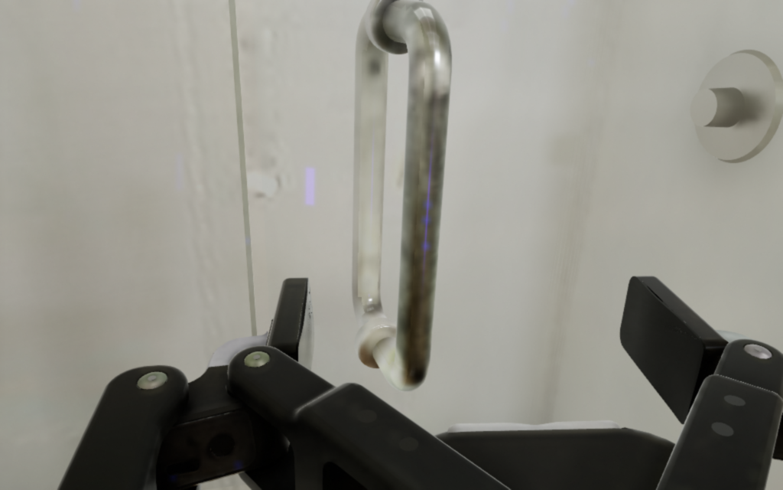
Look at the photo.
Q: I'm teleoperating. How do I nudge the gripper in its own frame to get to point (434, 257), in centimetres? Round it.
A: It's 1 centimetre to the right, 4 centimetres down and 13 centimetres forward.
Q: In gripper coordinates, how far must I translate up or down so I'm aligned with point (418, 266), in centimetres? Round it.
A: In gripper coordinates, the vertical correction needed to align with point (418, 266) is 5 centimetres down.
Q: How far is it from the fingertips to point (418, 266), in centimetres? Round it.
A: Estimated at 13 centimetres.
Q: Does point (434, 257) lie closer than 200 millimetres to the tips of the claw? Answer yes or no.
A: yes
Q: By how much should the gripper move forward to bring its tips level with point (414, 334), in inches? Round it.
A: That'd be 5 inches.
